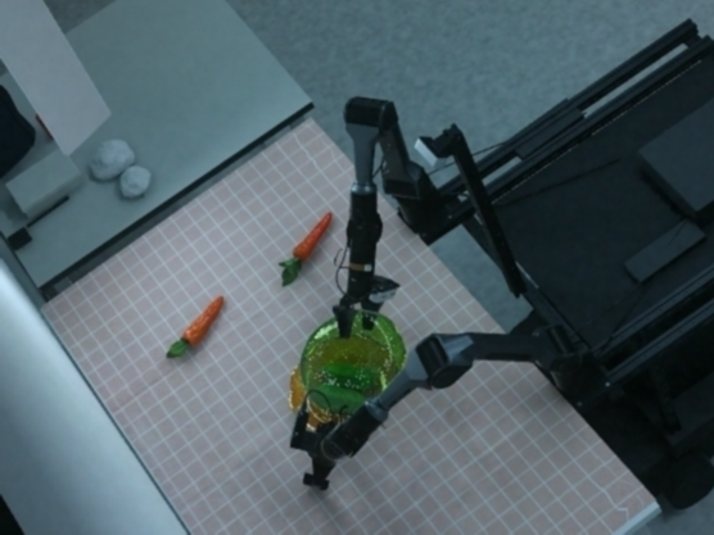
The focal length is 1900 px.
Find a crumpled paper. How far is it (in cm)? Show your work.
Location: (118, 153)
Endpoints: (92, 172), (128, 145)
Span in the image = √((128 - 92)² + (172 - 145)²) = 45 px
Physical span ≈ 11.1 cm
Distance = focal length × physical span / span in the image = 1900 × 11.1 / 45 = 468.7 cm
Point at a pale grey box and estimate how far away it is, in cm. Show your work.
Location: (27, 193)
Endpoints: (14, 198), (71, 160)
Span in the image = √((71 - 14)² + (198 - 160)²) = 69 px
Physical span ≈ 17.0 cm
Distance = focal length × physical span / span in the image = 1900 × 17.0 / 69 = 468.1 cm
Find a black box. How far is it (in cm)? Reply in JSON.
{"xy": [694, 163], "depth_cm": 423.9}
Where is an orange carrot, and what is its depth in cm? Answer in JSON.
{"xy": [298, 253], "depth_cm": 439.4}
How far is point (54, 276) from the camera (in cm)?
460.7
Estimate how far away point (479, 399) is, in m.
4.078
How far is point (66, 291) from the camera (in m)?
4.564
